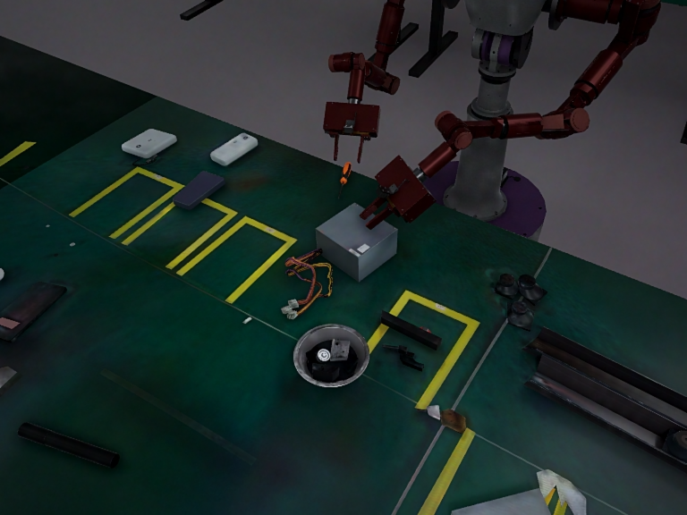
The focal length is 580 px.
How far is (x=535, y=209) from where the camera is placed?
91.31 inches

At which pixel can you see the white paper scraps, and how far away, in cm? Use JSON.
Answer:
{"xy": [547, 477], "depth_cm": 109.7}

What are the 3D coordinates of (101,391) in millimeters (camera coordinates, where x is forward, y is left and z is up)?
(1259, 521, -288)

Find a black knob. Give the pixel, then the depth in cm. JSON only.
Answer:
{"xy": [502, 289], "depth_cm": 141.4}

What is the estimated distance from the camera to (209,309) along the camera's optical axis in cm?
141.2

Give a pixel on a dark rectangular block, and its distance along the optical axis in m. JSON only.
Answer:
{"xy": [185, 198], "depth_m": 1.684}

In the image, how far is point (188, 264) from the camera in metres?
1.52

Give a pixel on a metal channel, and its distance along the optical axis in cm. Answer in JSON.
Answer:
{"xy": [575, 390], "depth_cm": 121.9}

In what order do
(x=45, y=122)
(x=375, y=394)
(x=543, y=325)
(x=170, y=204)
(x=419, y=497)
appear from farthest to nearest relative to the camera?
(x=45, y=122), (x=170, y=204), (x=543, y=325), (x=375, y=394), (x=419, y=497)

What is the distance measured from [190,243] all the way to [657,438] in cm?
118.3

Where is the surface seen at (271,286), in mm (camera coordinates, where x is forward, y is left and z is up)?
(1460, 180, -73)

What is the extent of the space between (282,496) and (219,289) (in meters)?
0.56

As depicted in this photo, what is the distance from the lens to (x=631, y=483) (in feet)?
3.56

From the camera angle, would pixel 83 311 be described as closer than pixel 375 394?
No

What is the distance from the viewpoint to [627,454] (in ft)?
3.69

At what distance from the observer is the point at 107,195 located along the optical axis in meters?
1.74

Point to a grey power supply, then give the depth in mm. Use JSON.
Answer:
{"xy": [358, 255], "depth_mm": 1406}

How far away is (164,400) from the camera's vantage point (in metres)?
1.24

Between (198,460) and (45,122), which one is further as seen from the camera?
(45,122)

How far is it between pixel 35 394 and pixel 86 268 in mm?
375

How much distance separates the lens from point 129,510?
3.537 ft

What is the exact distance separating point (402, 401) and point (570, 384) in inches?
13.87
